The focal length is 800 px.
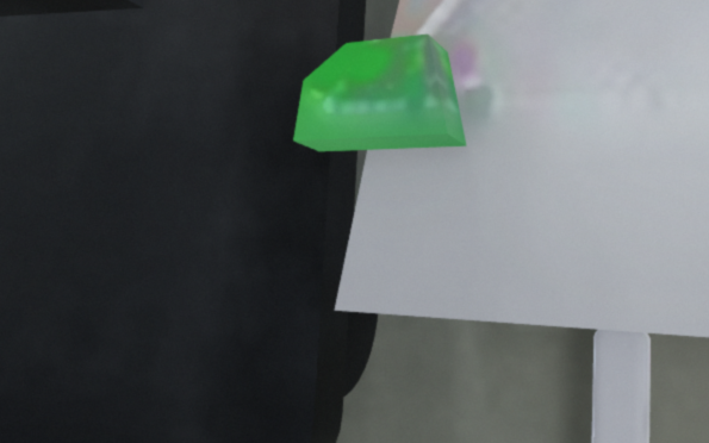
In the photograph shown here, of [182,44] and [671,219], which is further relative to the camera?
[182,44]

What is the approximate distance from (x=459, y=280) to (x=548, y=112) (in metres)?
0.074

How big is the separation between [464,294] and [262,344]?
14.3 cm

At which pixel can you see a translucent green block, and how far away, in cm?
(365,116), 32.2 cm

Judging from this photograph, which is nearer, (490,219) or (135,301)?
(490,219)

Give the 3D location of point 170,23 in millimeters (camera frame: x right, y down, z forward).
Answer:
(-112, -122, 477)

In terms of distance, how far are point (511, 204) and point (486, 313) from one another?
44mm

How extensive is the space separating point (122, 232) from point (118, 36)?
5.01 inches

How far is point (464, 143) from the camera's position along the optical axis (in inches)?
12.84

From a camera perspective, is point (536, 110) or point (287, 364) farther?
point (287, 364)

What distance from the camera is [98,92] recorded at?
0.495 meters

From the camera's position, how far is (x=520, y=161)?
0.320m

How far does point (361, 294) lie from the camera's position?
1.118ft

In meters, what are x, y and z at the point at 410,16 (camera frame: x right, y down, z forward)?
(0.024, -0.089, 0.346)

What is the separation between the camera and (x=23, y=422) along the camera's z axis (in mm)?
490

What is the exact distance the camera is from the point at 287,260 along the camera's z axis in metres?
0.426

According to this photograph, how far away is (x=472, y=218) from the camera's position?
0.325 metres

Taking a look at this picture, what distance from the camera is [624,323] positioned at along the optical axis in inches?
11.74
